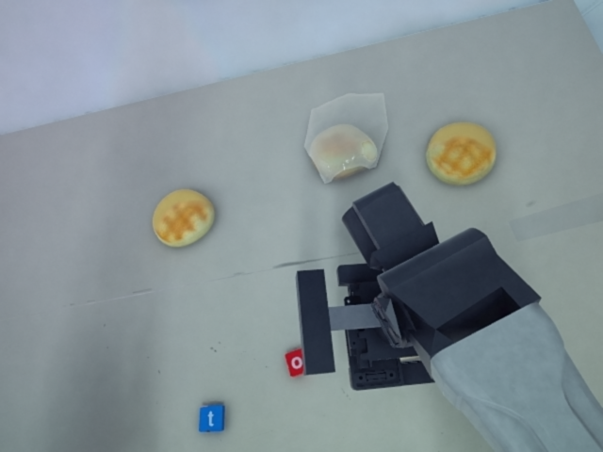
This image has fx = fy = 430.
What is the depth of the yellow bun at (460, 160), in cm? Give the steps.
Actual span ≈ 9.4 cm
Opposite edges: (460, 122), (460, 185)
Apparent span = 185 - 122 = 63 px
Distance from the camera = focal length * actual span / apparent span = 430 * 9.4 / 63 = 64.2 cm
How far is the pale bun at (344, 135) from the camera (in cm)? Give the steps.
Actual span ≈ 13.6 cm
Opposite edges: (306, 149), (387, 121)
Apparent span = sqrt((387 - 306)^2 + (149 - 121)^2) = 86 px
Distance from the camera = focal length * actual span / apparent span = 430 * 13.6 / 86 = 68.0 cm
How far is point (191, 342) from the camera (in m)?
0.616
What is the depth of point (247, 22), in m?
0.712
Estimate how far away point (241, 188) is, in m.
0.700
